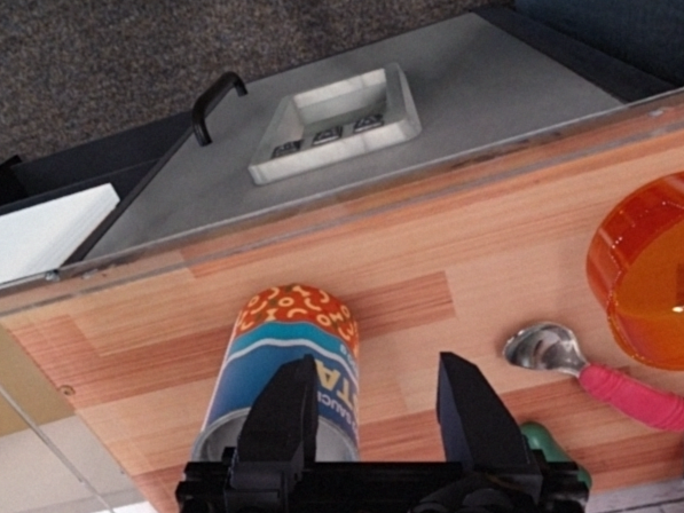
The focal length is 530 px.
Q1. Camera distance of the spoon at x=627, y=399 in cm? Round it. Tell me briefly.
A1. In this image, the depth of the spoon at x=627, y=399 is roughly 27 centimeters.

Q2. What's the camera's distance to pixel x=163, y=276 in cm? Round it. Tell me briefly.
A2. In this image, the depth of pixel x=163, y=276 is roughly 26 centimeters.

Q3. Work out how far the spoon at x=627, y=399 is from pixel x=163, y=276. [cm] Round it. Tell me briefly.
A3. As the crow flies, the spoon at x=627, y=399 to pixel x=163, y=276 is 24 centimeters.

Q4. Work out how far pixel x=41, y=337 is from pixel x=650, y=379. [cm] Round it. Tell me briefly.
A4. Taking depth into account, pixel x=41, y=337 and pixel x=650, y=379 are 32 centimeters apart.

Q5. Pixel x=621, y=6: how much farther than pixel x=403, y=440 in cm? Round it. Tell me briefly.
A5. How much farther pixel x=621, y=6 is than pixel x=403, y=440 from the camera: 10 centimeters.

